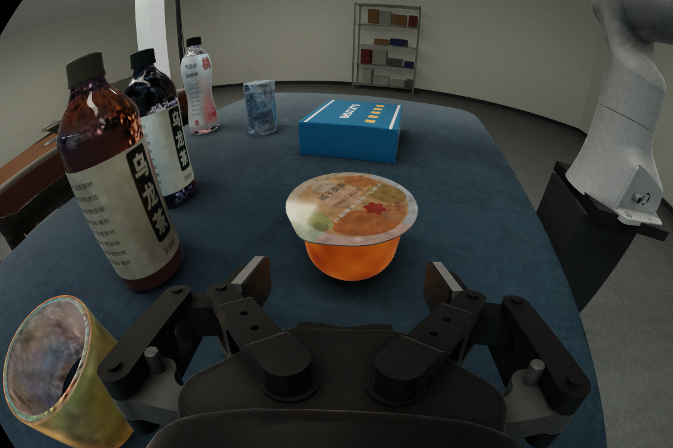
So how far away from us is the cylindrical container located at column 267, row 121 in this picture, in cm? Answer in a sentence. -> Relative to the camera, the cylindrical container located at column 267, row 121 sits at a depth of 45 cm.
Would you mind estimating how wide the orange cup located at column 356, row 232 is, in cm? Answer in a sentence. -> The orange cup located at column 356, row 232 is approximately 8 cm in width.
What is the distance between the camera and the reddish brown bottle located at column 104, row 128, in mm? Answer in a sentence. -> From the viewpoint of this photo, the reddish brown bottle located at column 104, row 128 is 108 mm away.
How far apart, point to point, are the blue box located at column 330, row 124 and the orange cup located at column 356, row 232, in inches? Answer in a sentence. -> As the crow flies, the blue box located at column 330, row 124 to the orange cup located at column 356, row 232 is 9 in.
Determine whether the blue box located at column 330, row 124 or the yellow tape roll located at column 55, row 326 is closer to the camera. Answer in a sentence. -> Checking the blue box located at column 330, row 124 against the yellow tape roll located at column 55, row 326, the one with less depth is the yellow tape roll.
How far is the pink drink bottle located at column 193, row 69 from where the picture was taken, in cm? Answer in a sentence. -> Relative to the camera, the pink drink bottle located at column 193, row 69 sits at a depth of 40 cm.
